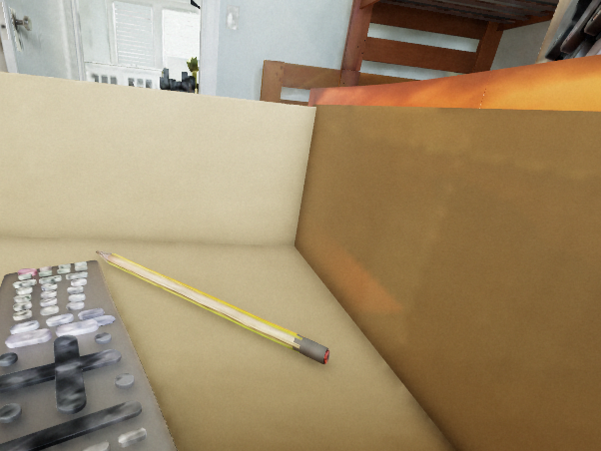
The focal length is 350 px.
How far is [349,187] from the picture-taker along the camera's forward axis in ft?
0.738

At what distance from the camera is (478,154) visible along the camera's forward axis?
0.450ft

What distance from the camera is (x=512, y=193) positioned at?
0.402 feet

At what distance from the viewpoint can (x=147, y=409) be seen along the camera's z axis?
0.289ft

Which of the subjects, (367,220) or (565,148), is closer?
(565,148)

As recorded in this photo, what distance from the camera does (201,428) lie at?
0.367 feet

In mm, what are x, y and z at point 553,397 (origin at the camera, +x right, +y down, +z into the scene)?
(67, 48, 101)

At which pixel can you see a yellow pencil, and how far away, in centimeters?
(227,308), 18.2 centimeters

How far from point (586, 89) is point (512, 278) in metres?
0.051

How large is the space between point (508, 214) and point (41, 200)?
0.281 metres

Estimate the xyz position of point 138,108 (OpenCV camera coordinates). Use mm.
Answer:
(-115, -79, 248)

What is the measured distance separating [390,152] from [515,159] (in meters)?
0.069

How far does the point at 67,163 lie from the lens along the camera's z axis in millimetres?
241

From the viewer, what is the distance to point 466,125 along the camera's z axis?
0.144 m

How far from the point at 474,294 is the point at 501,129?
0.175 ft

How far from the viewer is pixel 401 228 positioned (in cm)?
17.3

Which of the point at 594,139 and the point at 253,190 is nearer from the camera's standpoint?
the point at 594,139

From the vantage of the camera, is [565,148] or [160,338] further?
[160,338]
